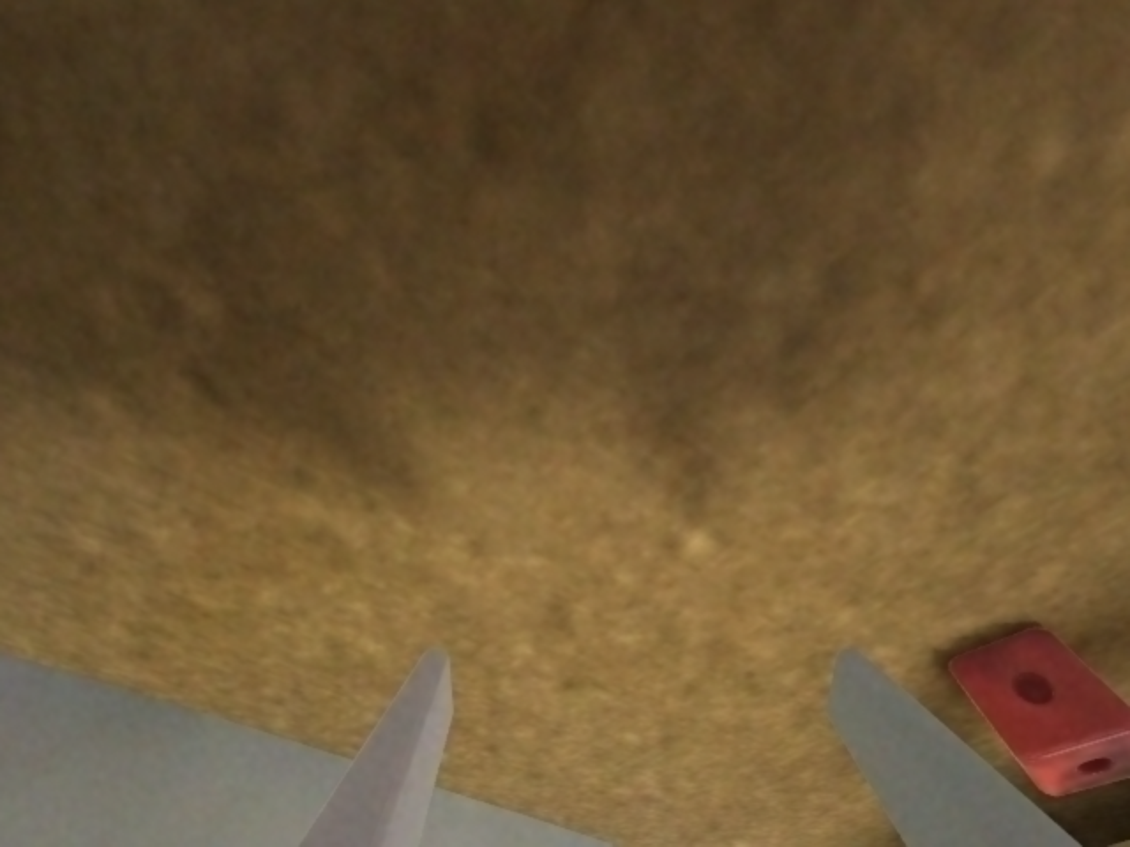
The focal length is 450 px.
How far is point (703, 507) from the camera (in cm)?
13.0
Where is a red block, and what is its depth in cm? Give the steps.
Pixel: (1051, 734)
Endpoints: (1006, 744), (1096, 675)
Apparent span = √((1096 - 1006)² + (744 - 675)²) = 113 px
Physical span ≈ 3.4 cm
Distance = focal length · physical span / apparent span = 450 · 3.4 / 113 = 13.5 cm
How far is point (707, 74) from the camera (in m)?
0.081
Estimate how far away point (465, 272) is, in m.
0.098
